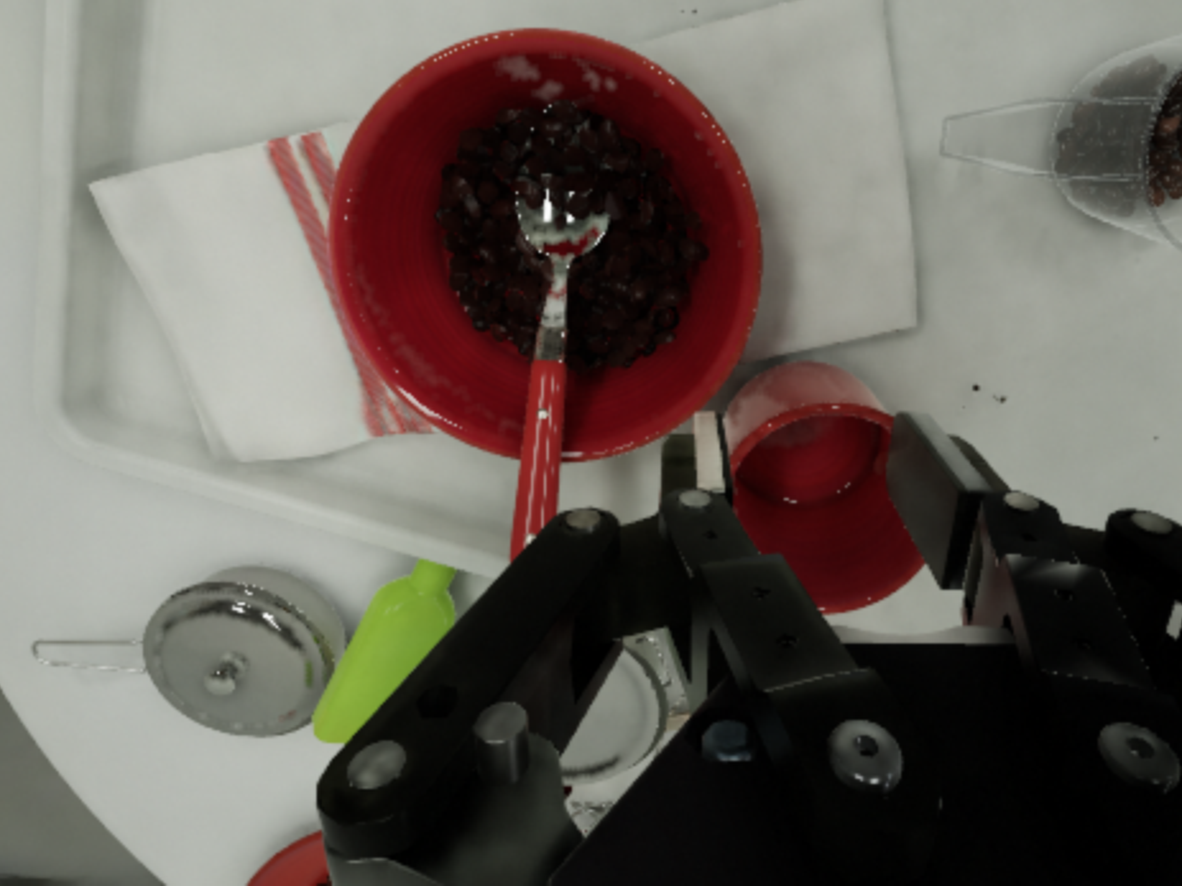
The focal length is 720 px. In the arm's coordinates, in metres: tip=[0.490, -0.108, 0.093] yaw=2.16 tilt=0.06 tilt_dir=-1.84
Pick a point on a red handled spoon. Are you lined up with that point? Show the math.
Red handled spoon: pixel (537, 453)
Where the gripper would land: (753, 292)
Error right in the image ≈ -0.089 m
Error up in the image ≈ -0.051 m
Image right, in the arm's axes = (cos(yaw), sin(yaw)) = (cos(2.16), sin(2.16)) = (-0.556, 0.831)
Image up, in the arm's axes = (-sin(yaw), cos(yaw)) = (-0.831, -0.556)
Move = error right × image right + error up × image up = -0.089 × (-0.556, 0.831) + (-0.051) × (-0.831, -0.556) = (0.092, -0.046) m
Target = tip + move = (0.490, -0.108) + (0.092, -0.046) = (0.582, -0.154) m
Distance to move = √(0.092² + (-0.046)²) = 0.103 m
Lined up (within 0.02 m)? 0.103 ≥ 0.02, so no
